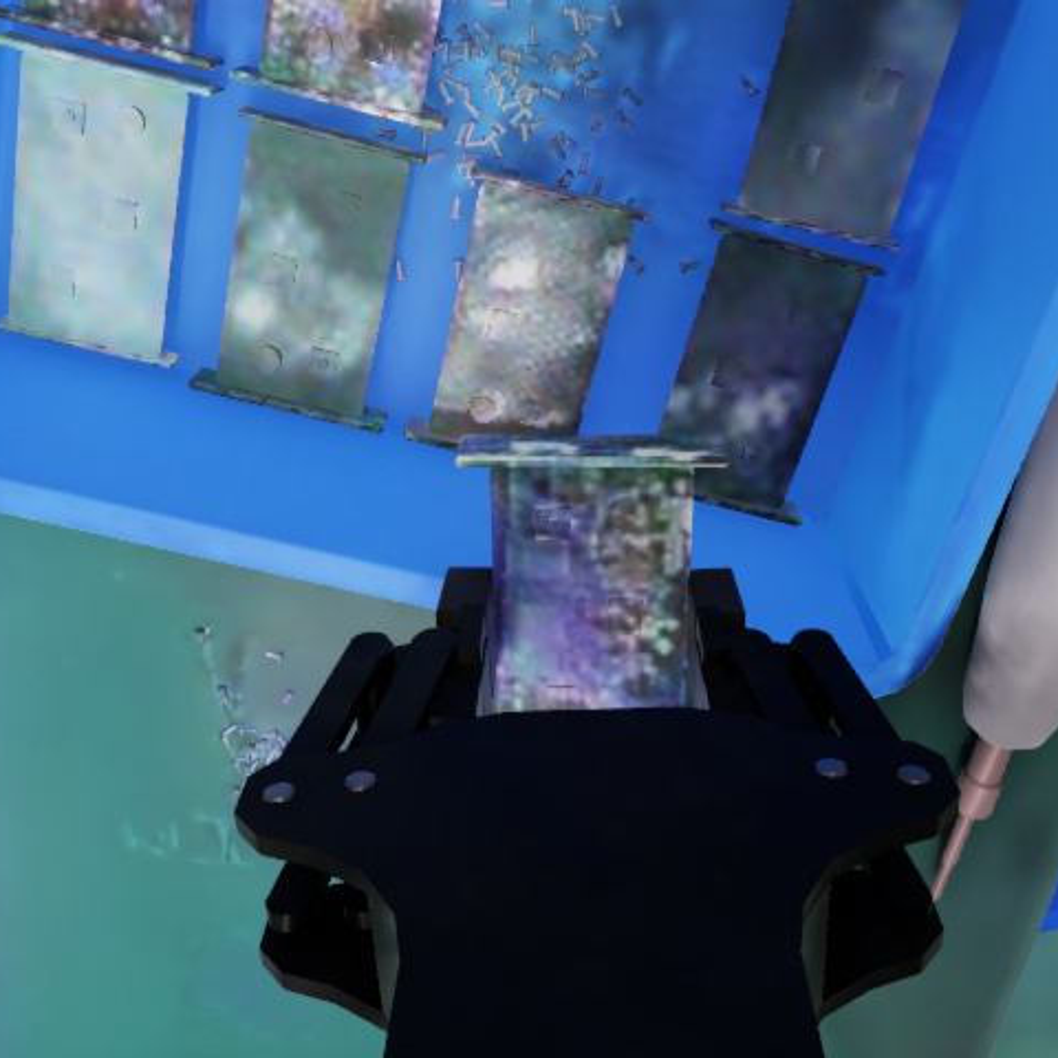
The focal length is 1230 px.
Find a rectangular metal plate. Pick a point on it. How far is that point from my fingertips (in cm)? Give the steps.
Where the fingertips would meet: pixel (590, 604), depth ≈ 22.4 cm
Rectangular metal plate: pixel (845, 175), depth ≈ 26.4 cm
Ahead = object depth - fingertip depth = 26.4 - 22.4 = 4.0 cm
Right of the fingertips ≈ 5.5 cm
Down from the fingertips ≈ -9.0 cm
Total distance = √(ahead² + right² + down²) = √(4.0² + 5.5² + (-9.0)²) = 11.3 cm
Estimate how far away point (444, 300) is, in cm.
28.4
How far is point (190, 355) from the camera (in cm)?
29.0
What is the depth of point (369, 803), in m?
0.153
